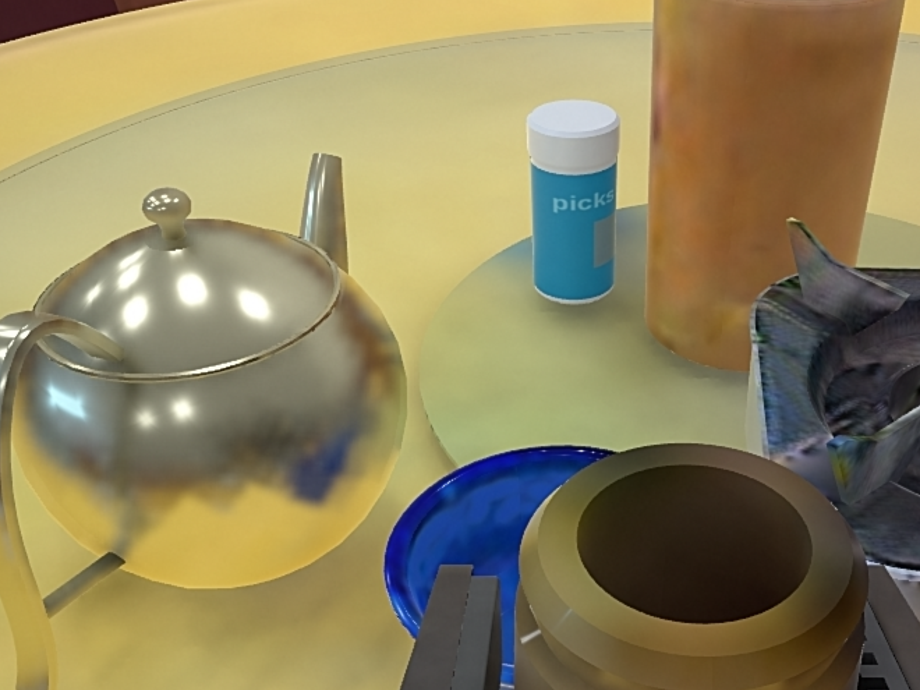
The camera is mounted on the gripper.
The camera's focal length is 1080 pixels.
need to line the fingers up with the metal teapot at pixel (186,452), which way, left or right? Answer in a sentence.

For alignment with the metal teapot at pixel (186,452), the direction of travel is left.

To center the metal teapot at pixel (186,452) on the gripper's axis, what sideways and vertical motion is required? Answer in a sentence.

It's 12.5 cm left and 6.2 cm down in the gripper's frame.

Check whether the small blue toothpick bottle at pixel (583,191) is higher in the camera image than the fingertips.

Yes.

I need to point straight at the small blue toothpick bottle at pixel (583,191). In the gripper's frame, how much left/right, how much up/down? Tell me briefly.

You'd move 0.6 cm left and 2.3 cm down.

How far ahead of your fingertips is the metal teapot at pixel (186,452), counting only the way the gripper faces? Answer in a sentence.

Only counting the approach direction, the metal teapot at pixel (186,452) is forward of the fingertip plane by 19.1 cm.

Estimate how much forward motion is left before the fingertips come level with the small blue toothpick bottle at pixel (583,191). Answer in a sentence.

The forward offset of the small blue toothpick bottle at pixel (583,191) from the gripper's fingertips along the gripper's pointing direction is 40.9 cm.

